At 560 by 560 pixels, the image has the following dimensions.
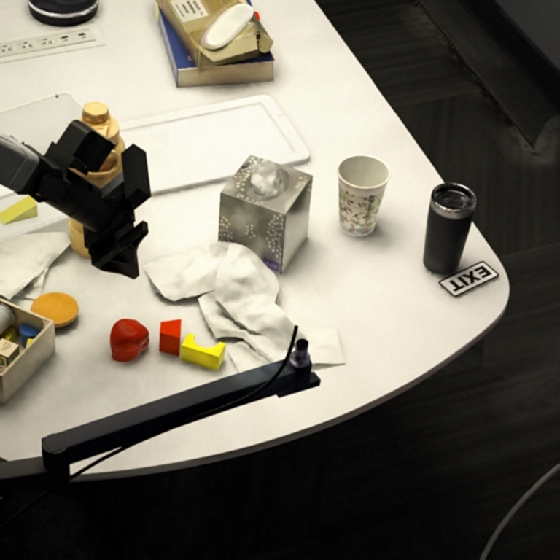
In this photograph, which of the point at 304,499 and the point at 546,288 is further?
the point at 546,288

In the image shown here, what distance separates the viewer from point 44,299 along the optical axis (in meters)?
2.237

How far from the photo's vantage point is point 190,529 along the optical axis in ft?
9.256

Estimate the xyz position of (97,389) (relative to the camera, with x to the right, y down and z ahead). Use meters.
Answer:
(-0.268, 0.160, 2.135)

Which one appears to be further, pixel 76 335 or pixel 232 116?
pixel 232 116

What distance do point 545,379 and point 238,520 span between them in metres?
0.787

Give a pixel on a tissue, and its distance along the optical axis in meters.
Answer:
[265, 173], 2.292 meters

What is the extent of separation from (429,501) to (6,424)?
1110 millimetres

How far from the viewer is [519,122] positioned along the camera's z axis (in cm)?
387.9

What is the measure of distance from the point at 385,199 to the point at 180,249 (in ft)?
1.240

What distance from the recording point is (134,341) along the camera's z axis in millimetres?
2157

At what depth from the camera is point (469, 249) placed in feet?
7.945

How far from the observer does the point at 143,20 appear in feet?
9.378

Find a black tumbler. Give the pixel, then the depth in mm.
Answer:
(439,225), 2294 mm

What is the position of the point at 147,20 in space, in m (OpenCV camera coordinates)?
(-0.260, -0.511, 2.861)

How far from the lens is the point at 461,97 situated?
155.32 inches

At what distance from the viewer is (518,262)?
346.1 centimetres

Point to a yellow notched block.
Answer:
(188, 349)

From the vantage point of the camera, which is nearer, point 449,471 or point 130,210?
point 130,210

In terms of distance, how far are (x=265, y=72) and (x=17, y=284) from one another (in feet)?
2.362
